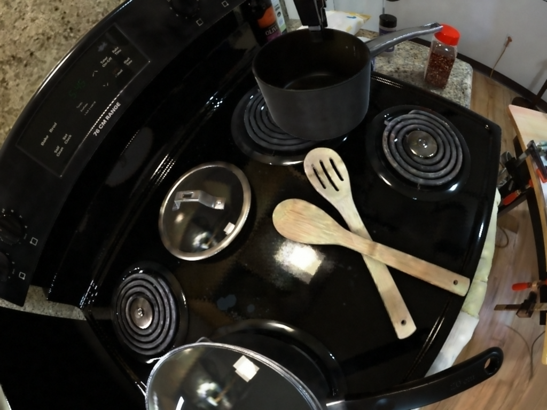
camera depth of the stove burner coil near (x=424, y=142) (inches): 13
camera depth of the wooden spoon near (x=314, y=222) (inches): 13
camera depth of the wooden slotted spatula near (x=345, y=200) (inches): 13
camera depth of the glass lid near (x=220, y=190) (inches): 15
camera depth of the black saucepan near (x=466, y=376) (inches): 5
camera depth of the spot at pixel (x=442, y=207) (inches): 12
